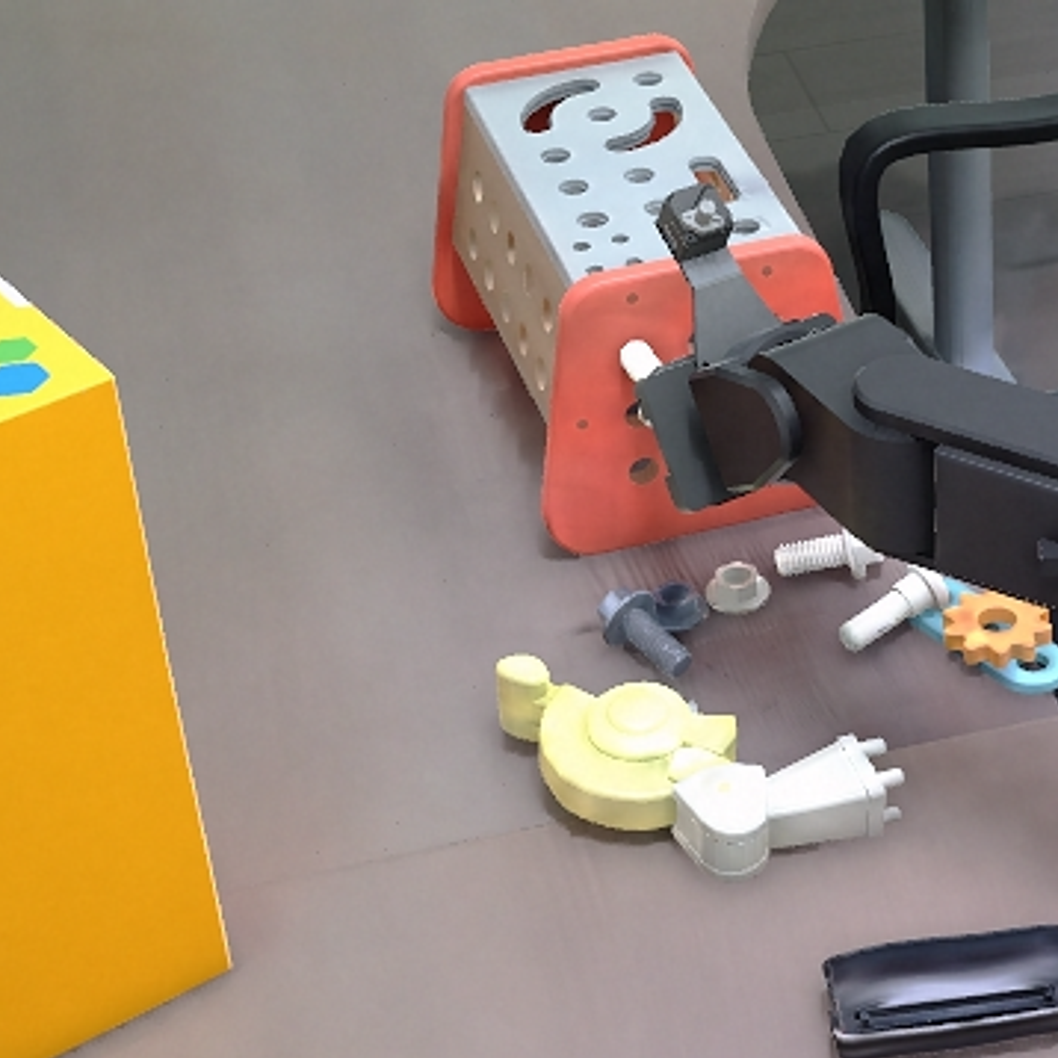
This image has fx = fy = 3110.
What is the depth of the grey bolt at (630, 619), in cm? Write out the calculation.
Physical size ≈ 4.9 cm
Opposite edges: (600, 603), (684, 647)
Size in the image = √((684 - 600)² + (647 - 603)²) = 95 px
Distance = focal length × physical size / size in the image = 3110 × 4.9 / 95 = 160.4 cm
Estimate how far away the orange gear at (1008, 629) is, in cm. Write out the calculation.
Physical size ≈ 5.4 cm
Opposite edges: (942, 629), (1052, 629)
Size in the image = 1052 - 942 = 110 px
Distance = focal length × physical size / size in the image = 3110 × 5.4 / 110 = 152.7 cm
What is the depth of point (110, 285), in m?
1.820
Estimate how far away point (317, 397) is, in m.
1.724
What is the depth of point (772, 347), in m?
1.376
